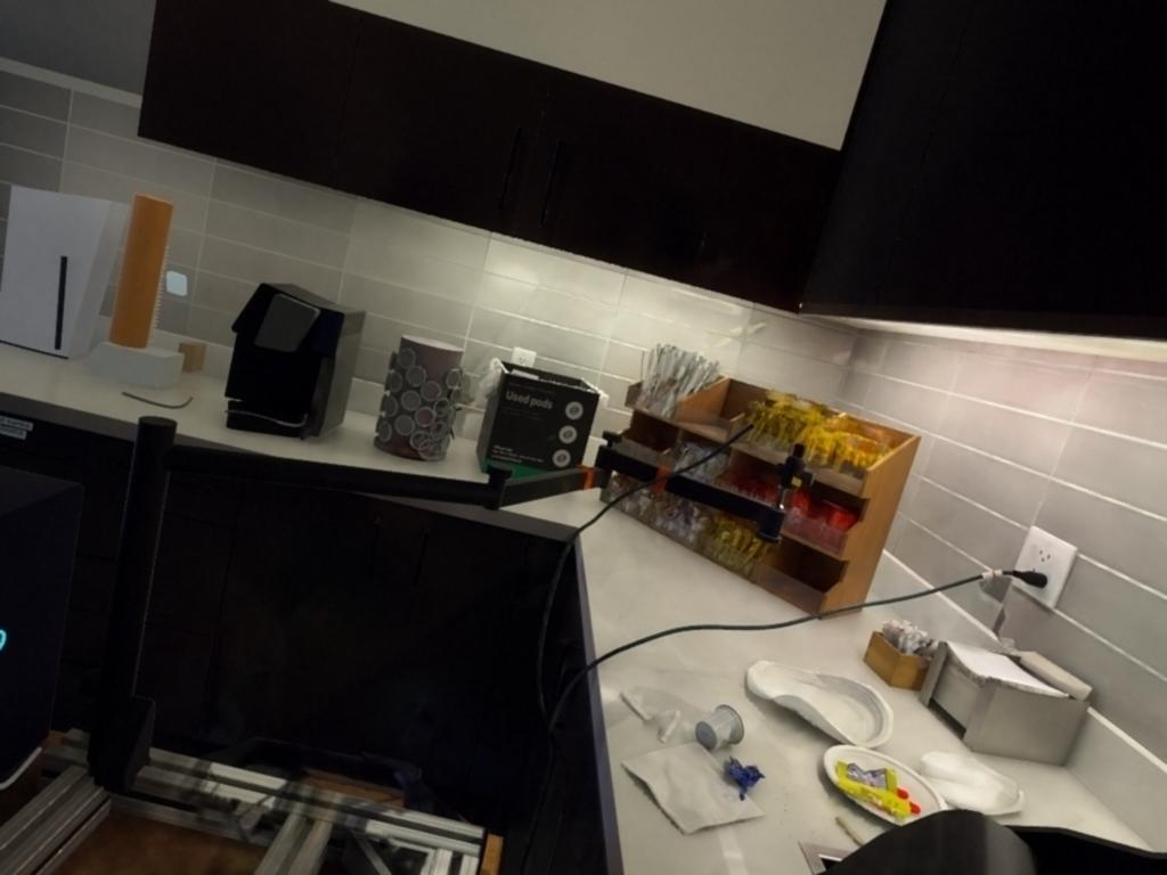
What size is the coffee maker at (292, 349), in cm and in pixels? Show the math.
Actual size ~ 31.1 cm
Opposite edges: (280, 407), (305, 289)
Size in pixels = sqrt((305 - 280)**2 + (407 - 289)**2) = 121 px
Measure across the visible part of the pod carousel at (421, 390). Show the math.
Actual size ~ 30.6 cm
Opposite edges: (407, 458), (433, 340)
Size in pixels = sqrt((433 - 407)**2 + (458 - 340)**2) = 121 px
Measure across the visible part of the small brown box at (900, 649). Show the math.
Actual size ~ 11.2 cm
Opposite edges: (887, 685), (909, 626)
Size in pixels = sqrt((909 - 887)**2 + (685 - 626)**2) = 63 px
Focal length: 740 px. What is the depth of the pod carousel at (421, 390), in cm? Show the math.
Distance = focal length * actual size / size in pixels = 740 * 30.6 / 121 = 187.1 cm
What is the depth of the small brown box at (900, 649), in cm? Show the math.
Distance = focal length * actual size / size in pixels = 740 * 11.2 / 63 = 131.6 cm
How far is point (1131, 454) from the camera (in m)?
1.172
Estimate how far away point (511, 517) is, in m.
1.672
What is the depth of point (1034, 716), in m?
1.099
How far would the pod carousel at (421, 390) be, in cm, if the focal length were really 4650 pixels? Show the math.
Distance = focal length * actual size / size in pixels = 4650 * 30.6 / 121 = 1176.0 cm
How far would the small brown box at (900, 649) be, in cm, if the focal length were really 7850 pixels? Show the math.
Distance = focal length * actual size / size in pixels = 7850 * 11.2 / 63 = 1395.6 cm
